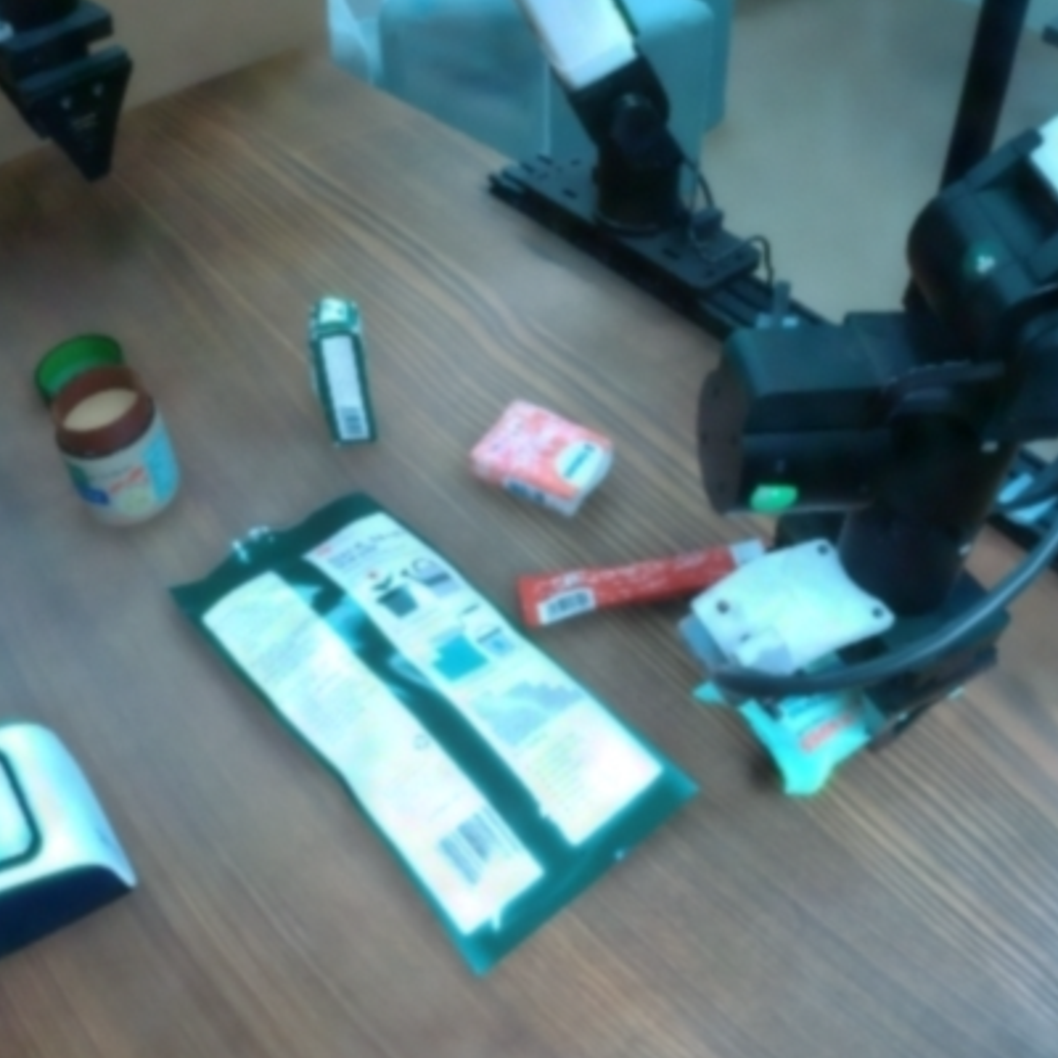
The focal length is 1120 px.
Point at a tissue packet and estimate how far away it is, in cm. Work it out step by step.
Position in the image: (525, 466)
Edge pixels: (487, 433), (595, 483)
Apparent span = √((595 − 487)² + (483 − 433)²) = 119 px
Real span ≈ 7.4 cm
Distance = focal length × real span / apparent span = 1120 × 7.4 / 119 = 69.6 cm
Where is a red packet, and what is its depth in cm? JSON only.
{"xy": [686, 580], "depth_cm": 62.4}
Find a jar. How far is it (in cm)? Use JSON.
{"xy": [117, 456], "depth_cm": 60.1}
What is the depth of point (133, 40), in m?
0.965
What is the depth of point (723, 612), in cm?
47.5
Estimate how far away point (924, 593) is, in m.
0.468
